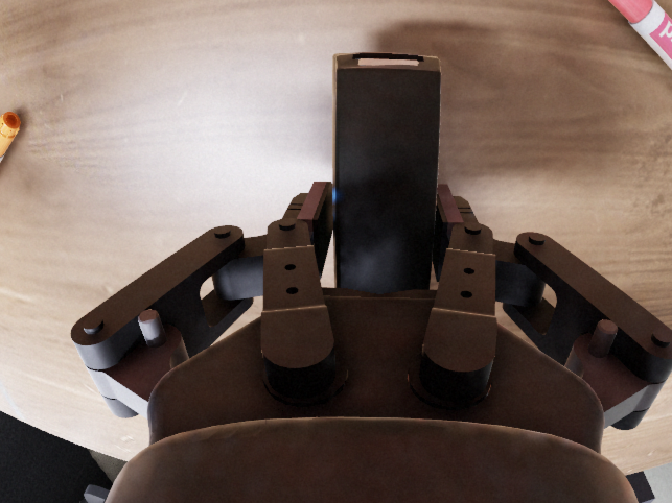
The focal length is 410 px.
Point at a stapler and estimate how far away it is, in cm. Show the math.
Position in the image: (404, 93)
Endpoints: (332, 173), (437, 173)
Span in pixels = 437 - 332 = 105 px
Actual span ~ 3.0 cm
Distance from the camera = focal length * actual span / span in pixels = 410 * 3.0 / 105 = 11.7 cm
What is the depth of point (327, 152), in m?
0.191
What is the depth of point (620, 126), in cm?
18.0
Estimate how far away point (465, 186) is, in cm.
19.5
